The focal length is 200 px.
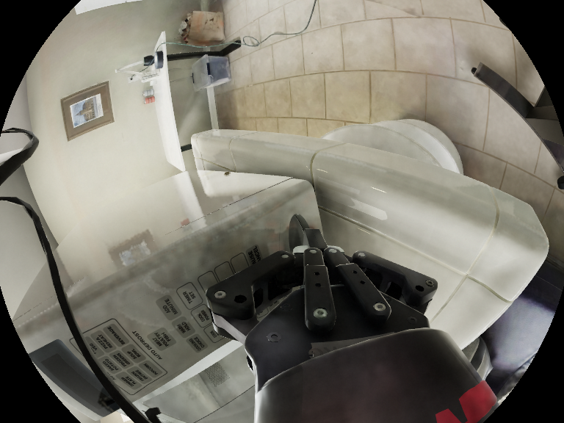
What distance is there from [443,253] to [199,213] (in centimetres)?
18.3

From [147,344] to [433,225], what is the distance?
0.20 meters

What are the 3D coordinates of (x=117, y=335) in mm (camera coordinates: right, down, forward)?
(-98, 73, 74)

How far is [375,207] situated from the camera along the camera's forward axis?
14.3 cm

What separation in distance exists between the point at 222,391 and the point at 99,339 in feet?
1.65

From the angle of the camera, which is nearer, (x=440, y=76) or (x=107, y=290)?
(x=107, y=290)

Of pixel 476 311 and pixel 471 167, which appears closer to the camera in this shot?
pixel 476 311

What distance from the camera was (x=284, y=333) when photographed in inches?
2.62

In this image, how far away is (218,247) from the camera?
115 mm

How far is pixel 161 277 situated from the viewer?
0.09 meters

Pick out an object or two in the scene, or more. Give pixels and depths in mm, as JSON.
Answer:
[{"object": "translucent box", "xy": [207, 76], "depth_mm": 1489}]

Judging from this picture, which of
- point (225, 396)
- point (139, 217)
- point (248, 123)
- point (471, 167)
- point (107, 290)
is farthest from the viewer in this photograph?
point (248, 123)

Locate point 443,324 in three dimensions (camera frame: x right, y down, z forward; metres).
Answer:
(0.148, 0.104, 0.120)

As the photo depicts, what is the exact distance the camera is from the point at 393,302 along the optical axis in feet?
0.26

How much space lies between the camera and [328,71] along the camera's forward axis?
0.97 meters

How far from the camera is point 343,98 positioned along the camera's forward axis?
39.28 inches

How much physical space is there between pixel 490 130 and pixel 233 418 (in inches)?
44.10

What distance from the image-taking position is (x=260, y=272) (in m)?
0.10
